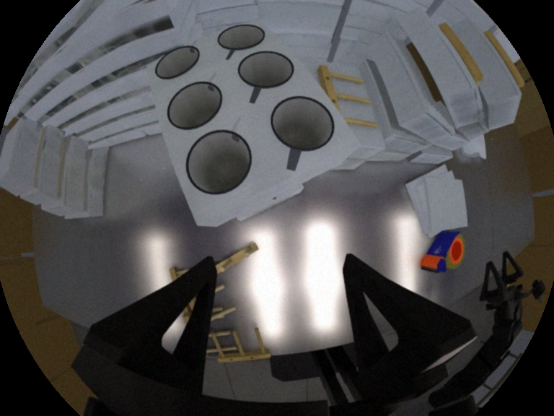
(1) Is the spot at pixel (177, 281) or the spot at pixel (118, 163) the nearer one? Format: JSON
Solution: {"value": "spot at pixel (177, 281)"}
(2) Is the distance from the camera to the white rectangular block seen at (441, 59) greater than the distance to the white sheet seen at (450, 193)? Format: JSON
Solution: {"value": false}
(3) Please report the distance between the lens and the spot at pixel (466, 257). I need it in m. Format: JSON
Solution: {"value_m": 0.458}
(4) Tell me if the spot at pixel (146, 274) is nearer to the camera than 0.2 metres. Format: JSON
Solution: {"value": false}
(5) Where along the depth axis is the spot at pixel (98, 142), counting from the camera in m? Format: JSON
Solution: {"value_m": 0.400}
